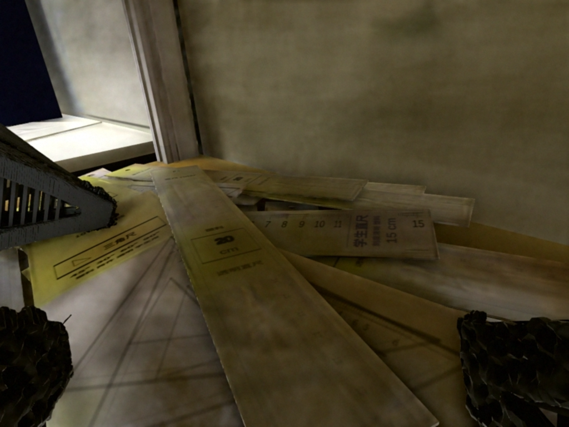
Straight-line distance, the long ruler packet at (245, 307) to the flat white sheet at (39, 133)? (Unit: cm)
approx 52.5 centimeters
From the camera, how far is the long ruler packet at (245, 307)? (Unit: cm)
10.8 centimeters from the camera.
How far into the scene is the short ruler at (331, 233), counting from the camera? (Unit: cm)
I'd say 17.0 centimeters.
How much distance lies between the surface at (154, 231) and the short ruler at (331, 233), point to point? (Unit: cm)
approx 9.2 centimeters
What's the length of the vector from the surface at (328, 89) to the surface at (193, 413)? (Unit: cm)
Roughly 25.2 centimeters in a straight line.
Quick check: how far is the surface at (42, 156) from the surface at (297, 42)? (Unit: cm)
I'd say 20.8 centimeters.
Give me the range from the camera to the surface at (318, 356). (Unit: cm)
About 8.8 centimeters from the camera.
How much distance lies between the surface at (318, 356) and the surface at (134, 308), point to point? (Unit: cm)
Roughly 7.5 centimeters in a straight line.
